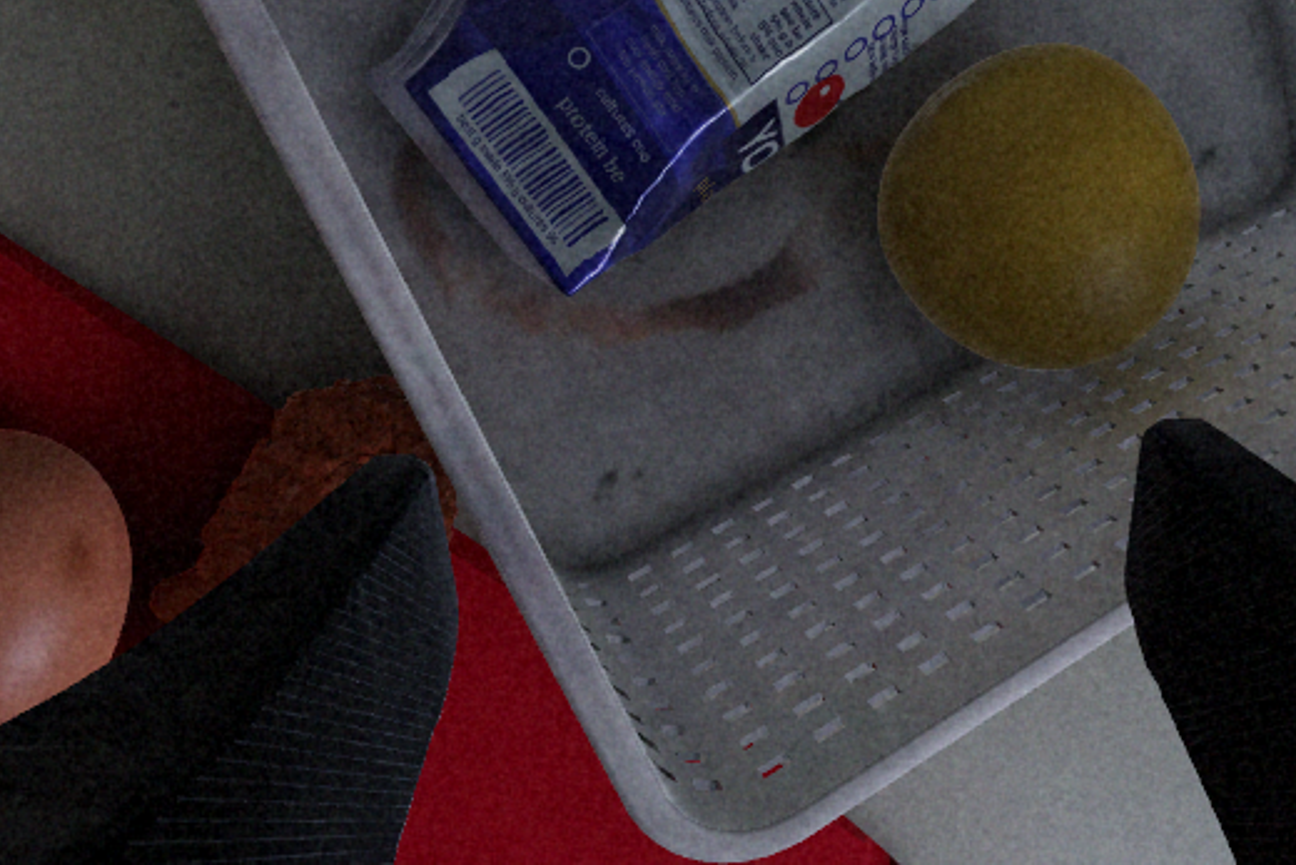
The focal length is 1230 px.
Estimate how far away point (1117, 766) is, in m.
0.315
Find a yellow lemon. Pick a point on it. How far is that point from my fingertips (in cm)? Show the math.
Where the fingertips would meet: pixel (793, 518), depth ≈ 12.7 cm
Yellow lemon: pixel (1072, 183), depth ≈ 20.4 cm
Ahead = object depth − fingertip depth = 20.4 − 12.7 = 7.7 cm
Right of the fingertips ≈ 4.6 cm
Down from the fingertips ≈ -4.6 cm
Straight-line distance = √(ahead² + right² + down²) = √(7.7² + 4.6² + (-4.6)²) = 10.1 cm
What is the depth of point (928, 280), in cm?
21.9
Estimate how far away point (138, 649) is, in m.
0.089
